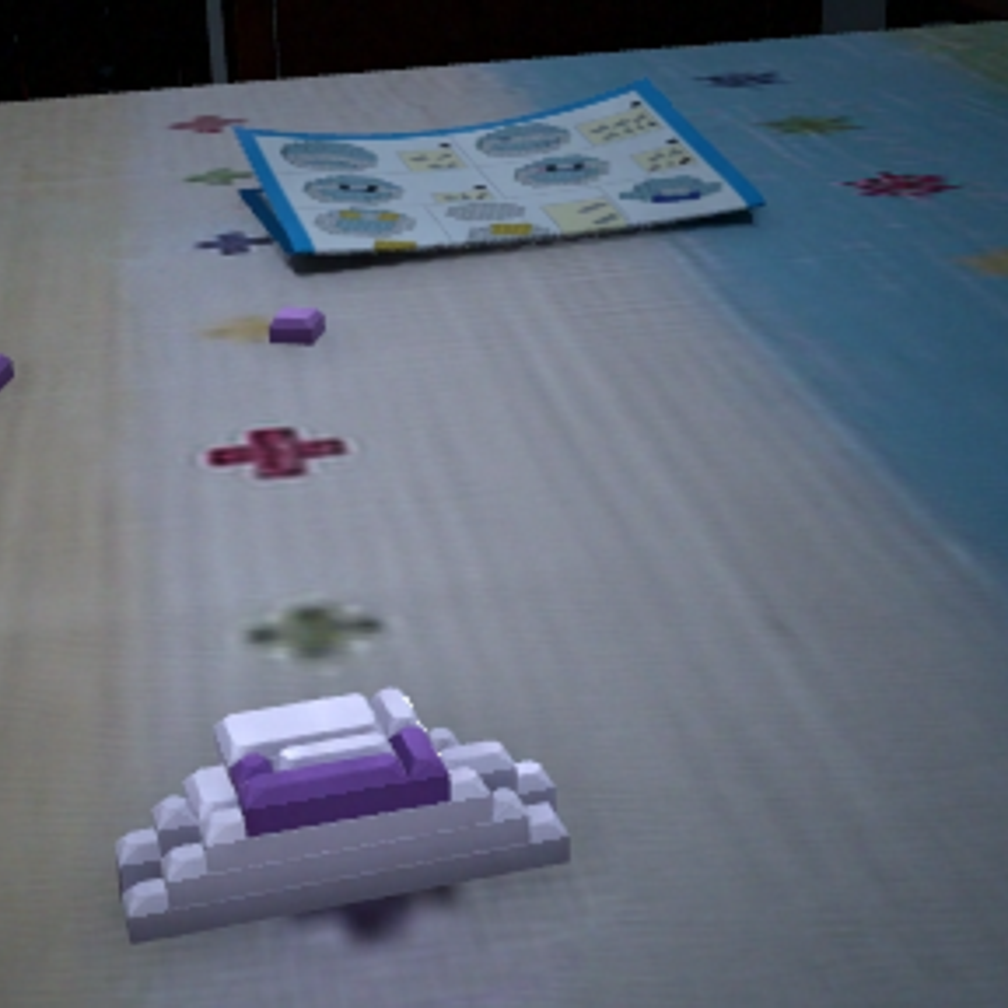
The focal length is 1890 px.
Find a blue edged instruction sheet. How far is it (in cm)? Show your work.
Position in the image: (344, 211)
Endpoints: (245, 200), (713, 144)
Span in pixels = √((713 - 245)² + (200 - 144)²) = 471 px
Physical span ≈ 10.5 cm
Distance from the camera = focal length · physical span / span in pixels = 1890 · 10.5 / 471 = 42.1 cm
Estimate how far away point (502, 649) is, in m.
0.230
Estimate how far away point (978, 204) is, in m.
0.394
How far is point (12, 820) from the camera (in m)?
0.201
